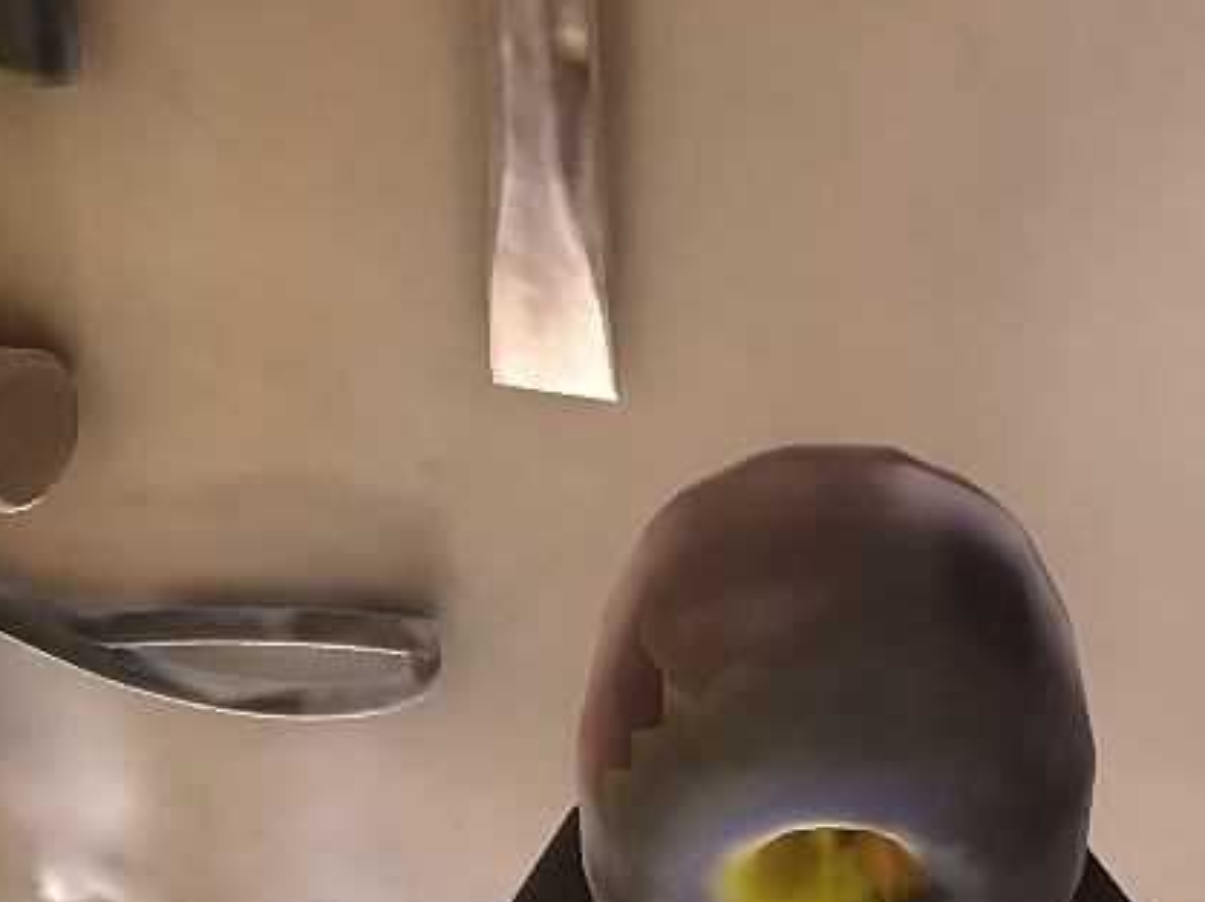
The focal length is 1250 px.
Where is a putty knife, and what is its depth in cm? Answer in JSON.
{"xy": [843, 747], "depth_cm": 6.1}
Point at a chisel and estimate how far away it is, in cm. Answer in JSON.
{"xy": [543, 87], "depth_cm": 18.4}
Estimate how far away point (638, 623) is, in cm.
6.5
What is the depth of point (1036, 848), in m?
0.067
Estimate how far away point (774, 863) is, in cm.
7.5
